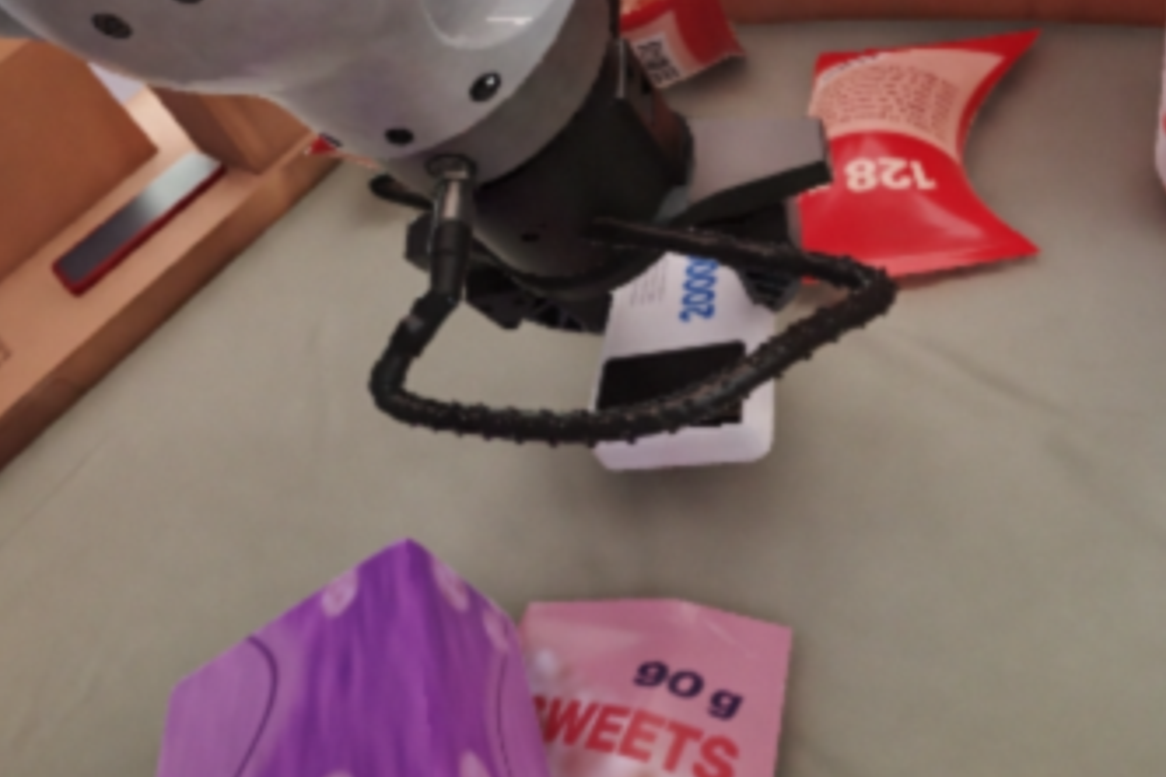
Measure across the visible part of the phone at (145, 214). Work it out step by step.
Actual size ≈ 16.0 cm
Edge pixels: (63, 283), (213, 158)
Size in pixels = √((213 - 63)² + (283 - 158)²) = 195 px
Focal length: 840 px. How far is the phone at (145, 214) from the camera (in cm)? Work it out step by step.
Depth = focal length × actual size / size in pixels = 840 × 16.0 / 195 = 68.9 cm
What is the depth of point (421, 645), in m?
0.26
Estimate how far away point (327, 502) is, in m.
0.44
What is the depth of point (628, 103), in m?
0.22
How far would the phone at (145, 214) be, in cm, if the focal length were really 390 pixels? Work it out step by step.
Depth = focal length × actual size / size in pixels = 390 × 16.0 / 195 = 32.0 cm
